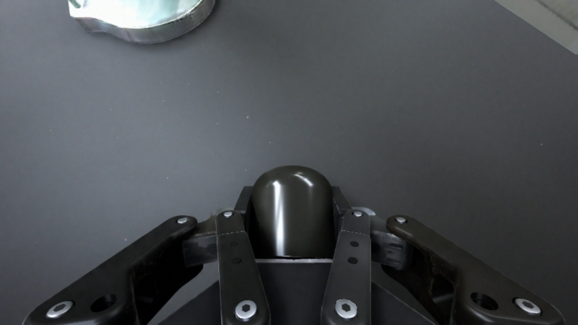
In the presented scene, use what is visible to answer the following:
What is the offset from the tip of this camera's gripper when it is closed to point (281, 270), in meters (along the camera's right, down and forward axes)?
(-0.004, 0.012, -0.082)

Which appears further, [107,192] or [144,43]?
[144,43]

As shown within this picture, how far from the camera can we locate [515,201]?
0.21 meters

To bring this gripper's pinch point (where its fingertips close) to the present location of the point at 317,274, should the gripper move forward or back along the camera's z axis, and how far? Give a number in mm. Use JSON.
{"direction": "back", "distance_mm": 84}

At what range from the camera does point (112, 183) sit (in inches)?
8.46

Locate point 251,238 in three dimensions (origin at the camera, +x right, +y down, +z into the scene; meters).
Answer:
(-0.020, 0.040, 0.125)

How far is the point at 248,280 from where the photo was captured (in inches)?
2.64

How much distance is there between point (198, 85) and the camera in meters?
0.25

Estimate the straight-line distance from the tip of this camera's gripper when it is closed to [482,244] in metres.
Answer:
0.16

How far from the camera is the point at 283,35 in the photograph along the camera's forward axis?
10.91 inches

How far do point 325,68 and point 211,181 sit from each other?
169 millimetres

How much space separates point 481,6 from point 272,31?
257 millimetres

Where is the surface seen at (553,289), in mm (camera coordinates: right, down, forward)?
(202, 97, 182)

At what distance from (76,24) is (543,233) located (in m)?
0.53

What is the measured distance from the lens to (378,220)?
0.380ft

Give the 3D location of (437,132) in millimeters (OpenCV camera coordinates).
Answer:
(144, -29, 231)

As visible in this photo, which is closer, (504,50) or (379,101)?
(379,101)

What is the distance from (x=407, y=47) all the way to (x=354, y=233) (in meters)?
0.26

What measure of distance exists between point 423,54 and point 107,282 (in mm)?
322

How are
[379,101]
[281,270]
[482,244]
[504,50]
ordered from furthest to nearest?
[504,50]
[379,101]
[482,244]
[281,270]

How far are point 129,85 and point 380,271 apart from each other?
30.2 cm

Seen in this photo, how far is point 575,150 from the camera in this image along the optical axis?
22.2cm

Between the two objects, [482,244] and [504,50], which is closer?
[482,244]

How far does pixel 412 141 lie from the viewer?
0.23 meters

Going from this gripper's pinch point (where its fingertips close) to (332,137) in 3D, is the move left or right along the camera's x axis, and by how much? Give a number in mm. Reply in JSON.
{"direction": "right", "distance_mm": 40}

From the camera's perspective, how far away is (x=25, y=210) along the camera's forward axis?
207mm

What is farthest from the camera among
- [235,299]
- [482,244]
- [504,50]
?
[504,50]
